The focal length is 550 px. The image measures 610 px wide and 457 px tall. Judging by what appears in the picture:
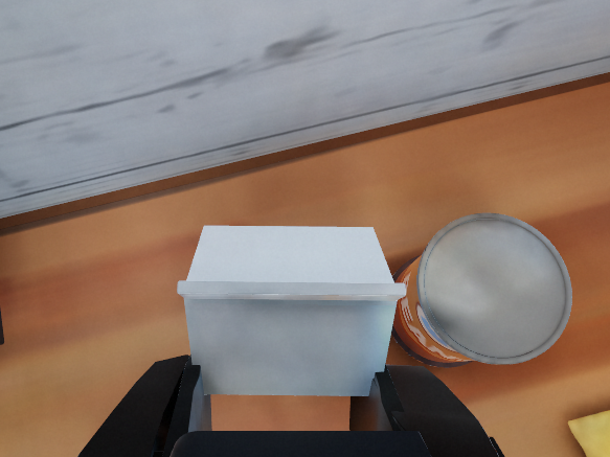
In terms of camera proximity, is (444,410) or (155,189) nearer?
(444,410)

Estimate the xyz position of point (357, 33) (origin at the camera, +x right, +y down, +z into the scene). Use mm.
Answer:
(16, -59, 166)

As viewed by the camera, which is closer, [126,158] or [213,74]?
[213,74]

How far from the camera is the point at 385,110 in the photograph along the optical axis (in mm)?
226

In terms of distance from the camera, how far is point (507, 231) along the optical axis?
0.171m

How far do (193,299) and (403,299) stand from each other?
107 millimetres

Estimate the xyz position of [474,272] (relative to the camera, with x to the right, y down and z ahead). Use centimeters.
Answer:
(5.0, 1.3, 16.7)

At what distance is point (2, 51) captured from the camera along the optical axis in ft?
0.427

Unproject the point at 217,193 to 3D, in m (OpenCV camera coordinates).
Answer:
(-0.037, -0.015, 0.230)

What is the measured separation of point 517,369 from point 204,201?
14.1 cm

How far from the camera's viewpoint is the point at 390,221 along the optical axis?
9.04 inches

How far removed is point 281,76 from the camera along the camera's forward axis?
178mm

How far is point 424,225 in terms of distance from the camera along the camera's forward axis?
23.0 centimetres

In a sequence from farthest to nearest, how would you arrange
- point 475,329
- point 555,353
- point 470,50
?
point 555,353
point 470,50
point 475,329

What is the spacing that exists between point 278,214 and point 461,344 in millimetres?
96

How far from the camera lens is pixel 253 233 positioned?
0.410 ft

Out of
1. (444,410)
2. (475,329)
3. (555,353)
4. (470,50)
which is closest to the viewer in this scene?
(444,410)

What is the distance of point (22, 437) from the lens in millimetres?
201

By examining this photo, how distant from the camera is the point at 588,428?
0.673ft

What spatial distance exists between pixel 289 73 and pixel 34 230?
127mm

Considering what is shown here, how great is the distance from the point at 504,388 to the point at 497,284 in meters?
0.068

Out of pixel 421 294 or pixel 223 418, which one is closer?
pixel 421 294

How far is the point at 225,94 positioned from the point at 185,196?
2.50 inches
